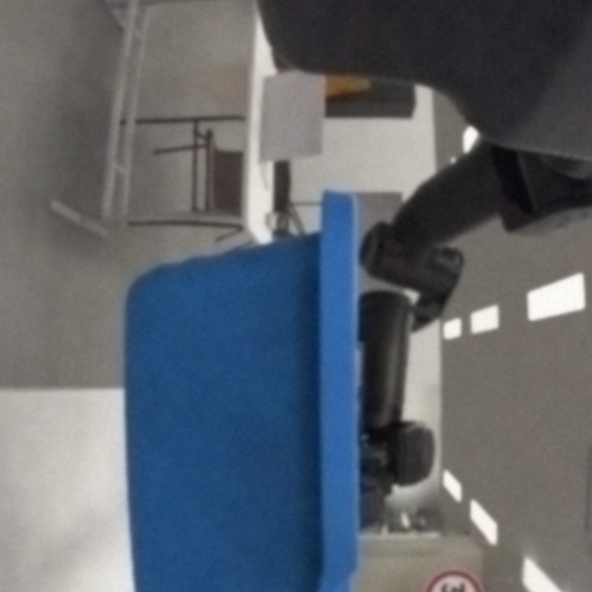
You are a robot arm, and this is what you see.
Which object lies further away from the lens, the table at (253, 201) or the blue bin at (289, 553)? -> table
Depth estimate for the surface at (28, 218), please. (Unit: m) A rough figure will do. Just the number. -> 1.83
Checking: how far is the surface at (54, 429) from my camera right now, in m? A rough figure will do. Just the number. -> 0.54
If I'm looking through this camera, how far away is the surface at (306, 407), in m? A rough figure will do. Just the number. -> 0.17
Is the surface at (309, 278) at a shallower depth than the surface at (469, 193)? Answer yes or no. -> Yes.
What depth does the camera see the surface at (354, 316) at, in m? A rough figure will do. Just the number. -> 0.16
